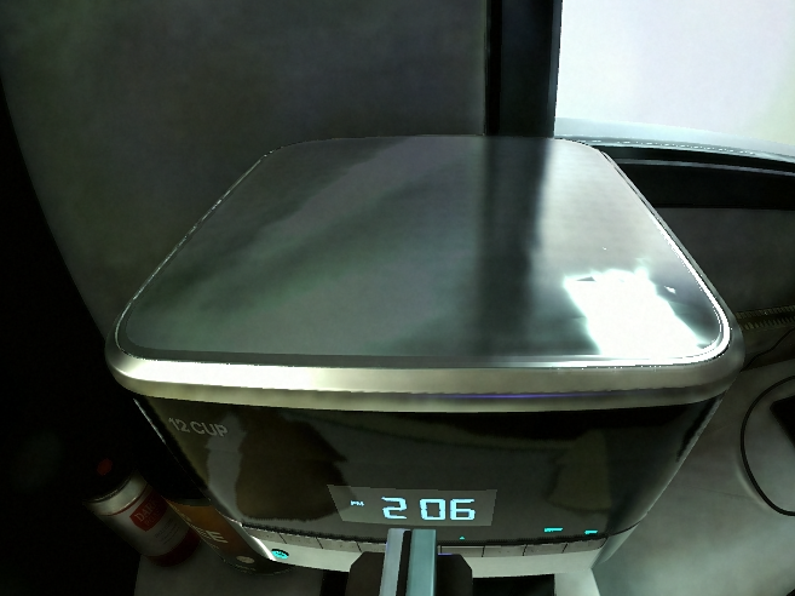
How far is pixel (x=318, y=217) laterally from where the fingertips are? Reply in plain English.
It comes to 0.042 meters to the left.
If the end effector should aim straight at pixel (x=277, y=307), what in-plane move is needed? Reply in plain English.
Shift it 0.041 meters to the left and 0.046 meters up.
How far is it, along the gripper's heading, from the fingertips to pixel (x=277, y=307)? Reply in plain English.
Pixel (x=277, y=307): 0.044 meters.
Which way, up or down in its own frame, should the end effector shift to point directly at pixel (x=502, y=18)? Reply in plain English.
In the tool frame, the vertical direction toward pixel (x=502, y=18) is up.
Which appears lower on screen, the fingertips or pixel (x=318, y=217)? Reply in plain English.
In the photo, the fingertips appear lower than pixel (x=318, y=217).
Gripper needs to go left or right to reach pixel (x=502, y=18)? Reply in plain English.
I'm going with right.
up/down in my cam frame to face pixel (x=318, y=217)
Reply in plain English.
Head up to aim at pixel (x=318, y=217).
